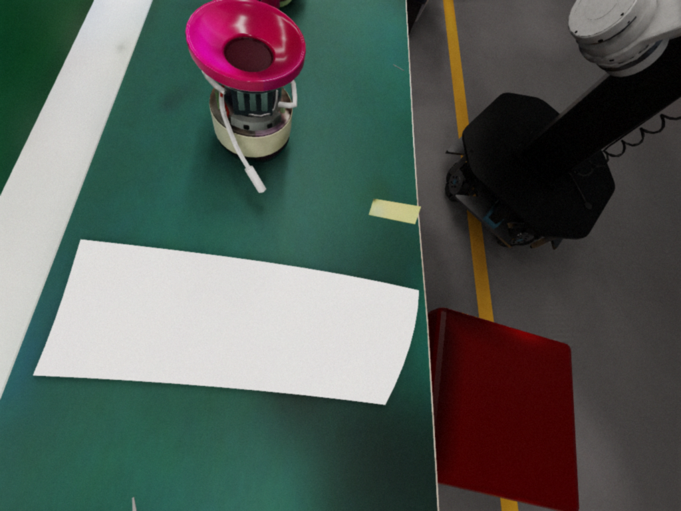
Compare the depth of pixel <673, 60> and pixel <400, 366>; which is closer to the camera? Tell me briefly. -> I'd say pixel <400, 366>.
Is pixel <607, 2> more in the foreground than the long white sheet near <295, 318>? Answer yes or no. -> No.
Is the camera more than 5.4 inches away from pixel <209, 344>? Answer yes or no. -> Yes.
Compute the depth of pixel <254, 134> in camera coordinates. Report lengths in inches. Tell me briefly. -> I'd say 9.8 inches.
